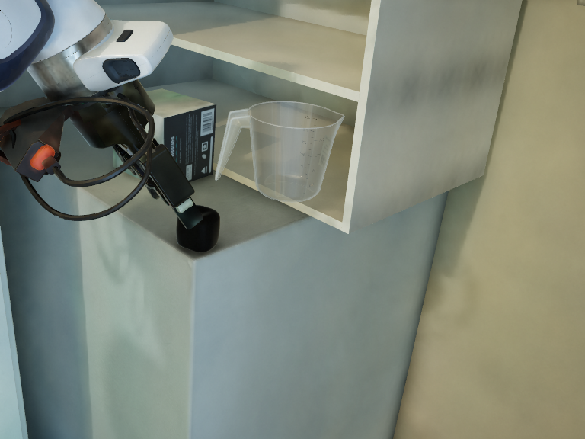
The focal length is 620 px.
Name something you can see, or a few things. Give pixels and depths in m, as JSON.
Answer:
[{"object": "clear plastic container", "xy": [293, 149], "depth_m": 0.848}]

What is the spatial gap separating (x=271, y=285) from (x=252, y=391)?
18.3 centimetres

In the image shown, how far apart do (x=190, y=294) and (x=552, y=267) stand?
0.662m

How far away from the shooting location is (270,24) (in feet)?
4.006

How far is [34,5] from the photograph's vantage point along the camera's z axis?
0.483 m

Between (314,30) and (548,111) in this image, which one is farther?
(314,30)

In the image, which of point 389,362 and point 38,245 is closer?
point 38,245

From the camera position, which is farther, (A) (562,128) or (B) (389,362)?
(B) (389,362)

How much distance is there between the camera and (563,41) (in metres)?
0.980

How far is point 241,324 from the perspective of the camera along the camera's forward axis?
0.872m

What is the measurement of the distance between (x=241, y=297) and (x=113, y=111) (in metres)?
0.356

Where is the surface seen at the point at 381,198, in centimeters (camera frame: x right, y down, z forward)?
(12.8, -3.0, 89.1)

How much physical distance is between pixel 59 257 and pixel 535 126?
2.720ft

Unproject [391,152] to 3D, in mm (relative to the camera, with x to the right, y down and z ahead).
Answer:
(138, -94, 865)

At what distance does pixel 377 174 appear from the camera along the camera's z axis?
86.0 centimetres

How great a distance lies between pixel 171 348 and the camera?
0.849 m

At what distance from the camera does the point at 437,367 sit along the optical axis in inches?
52.15

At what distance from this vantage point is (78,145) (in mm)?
1079
